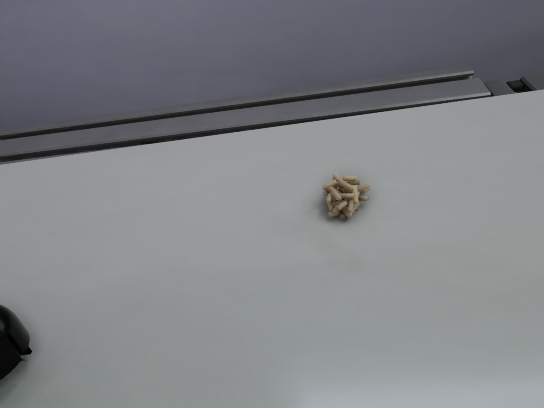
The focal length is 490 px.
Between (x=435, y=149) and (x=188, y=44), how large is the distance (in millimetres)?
178

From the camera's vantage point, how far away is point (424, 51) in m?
0.30

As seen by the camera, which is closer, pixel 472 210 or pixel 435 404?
pixel 435 404

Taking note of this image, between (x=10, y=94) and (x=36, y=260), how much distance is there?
0.658 ft

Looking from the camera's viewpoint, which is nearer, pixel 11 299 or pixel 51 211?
pixel 11 299

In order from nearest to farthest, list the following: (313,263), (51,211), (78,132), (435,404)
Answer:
(435,404) → (313,263) → (51,211) → (78,132)

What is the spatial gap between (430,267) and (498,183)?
4.8 cm

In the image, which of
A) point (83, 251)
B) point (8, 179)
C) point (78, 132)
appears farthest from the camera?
point (78, 132)

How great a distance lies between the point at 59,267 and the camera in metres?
0.17

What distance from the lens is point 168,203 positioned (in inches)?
7.41

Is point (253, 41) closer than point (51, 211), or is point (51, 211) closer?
point (51, 211)

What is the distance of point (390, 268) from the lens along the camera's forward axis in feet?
0.46

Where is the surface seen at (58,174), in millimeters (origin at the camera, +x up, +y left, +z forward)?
(14, 98, 224)

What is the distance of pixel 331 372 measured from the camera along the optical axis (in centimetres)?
11.6

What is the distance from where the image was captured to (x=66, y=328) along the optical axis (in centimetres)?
14.2

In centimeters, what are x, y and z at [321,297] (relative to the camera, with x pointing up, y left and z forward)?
(-2.6, -1.4, 13.6)

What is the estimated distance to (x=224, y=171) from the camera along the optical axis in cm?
20.1

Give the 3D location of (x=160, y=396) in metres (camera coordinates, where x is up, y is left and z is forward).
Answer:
(-0.047, 0.027, 0.118)

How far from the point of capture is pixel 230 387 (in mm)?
117

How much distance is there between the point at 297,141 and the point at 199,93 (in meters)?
0.13

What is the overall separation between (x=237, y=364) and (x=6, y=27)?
27.8 cm

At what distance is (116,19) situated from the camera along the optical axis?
0.29 metres

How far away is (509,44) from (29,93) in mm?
307
